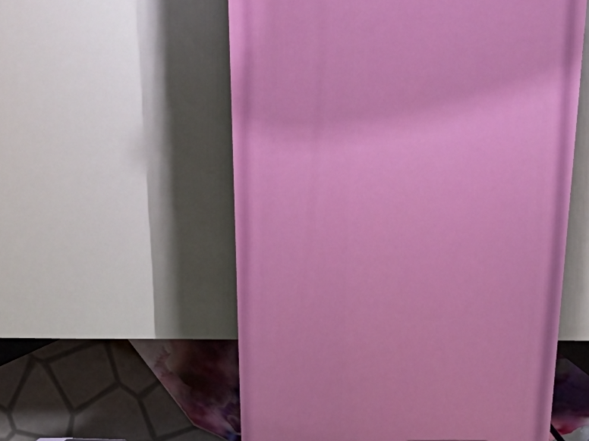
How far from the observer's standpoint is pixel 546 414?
9.4cm

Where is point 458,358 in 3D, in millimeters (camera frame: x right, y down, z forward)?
(33, 28, 95)

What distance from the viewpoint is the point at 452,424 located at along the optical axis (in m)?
0.096

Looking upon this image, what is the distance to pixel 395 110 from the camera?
94 millimetres

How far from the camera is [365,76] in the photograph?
9.4 centimetres

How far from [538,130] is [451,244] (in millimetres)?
27

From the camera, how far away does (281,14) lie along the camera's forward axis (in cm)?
9.6

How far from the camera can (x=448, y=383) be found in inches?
3.77

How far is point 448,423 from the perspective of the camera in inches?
3.78

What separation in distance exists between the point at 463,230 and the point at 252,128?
0.152ft

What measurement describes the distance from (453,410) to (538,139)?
5.7 cm

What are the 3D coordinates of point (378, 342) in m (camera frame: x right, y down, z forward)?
(0.017, 0.025, 0.097)

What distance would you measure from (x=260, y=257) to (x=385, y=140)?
0.112 ft

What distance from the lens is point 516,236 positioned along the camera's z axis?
0.093 meters

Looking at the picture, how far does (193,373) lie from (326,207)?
3.186 feet

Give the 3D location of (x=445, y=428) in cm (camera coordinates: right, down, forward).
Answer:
(3.1, 4.3, 9.6)

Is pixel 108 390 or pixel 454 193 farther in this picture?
pixel 108 390

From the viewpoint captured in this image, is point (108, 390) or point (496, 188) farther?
point (108, 390)

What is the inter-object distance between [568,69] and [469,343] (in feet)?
0.186

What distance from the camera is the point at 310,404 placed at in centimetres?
9.9

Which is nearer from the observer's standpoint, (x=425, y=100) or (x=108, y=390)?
(x=425, y=100)
